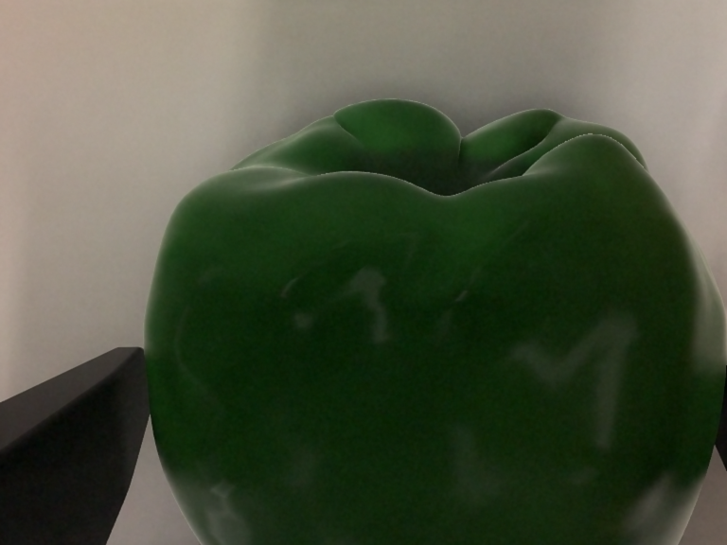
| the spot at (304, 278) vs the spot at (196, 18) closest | the spot at (304, 278) |
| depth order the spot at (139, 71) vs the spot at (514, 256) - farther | the spot at (139, 71) |
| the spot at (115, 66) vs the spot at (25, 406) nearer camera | the spot at (25, 406) |
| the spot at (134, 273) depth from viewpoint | 16 cm |
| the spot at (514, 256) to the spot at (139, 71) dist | 11 cm |
